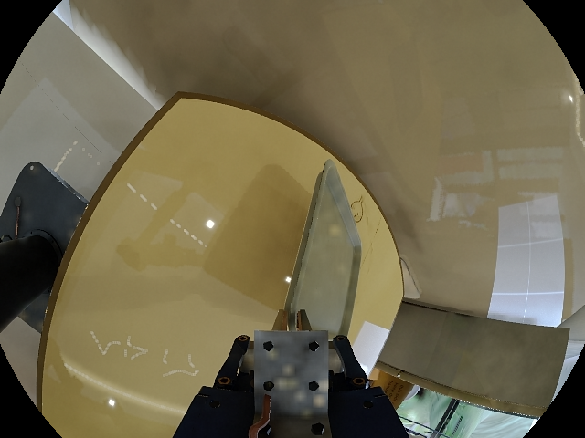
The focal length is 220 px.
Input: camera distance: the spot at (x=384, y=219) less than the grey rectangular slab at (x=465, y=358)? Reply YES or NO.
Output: YES
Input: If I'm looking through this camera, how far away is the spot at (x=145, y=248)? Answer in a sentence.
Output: The estimated depth of the spot at (x=145, y=248) from the camera is 236 millimetres.
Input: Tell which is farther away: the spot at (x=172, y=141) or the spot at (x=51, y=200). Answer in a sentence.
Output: In terms of distance to the camera, between the spot at (x=172, y=141) and the spot at (x=51, y=200) the larger belongs to the spot at (x=51, y=200).
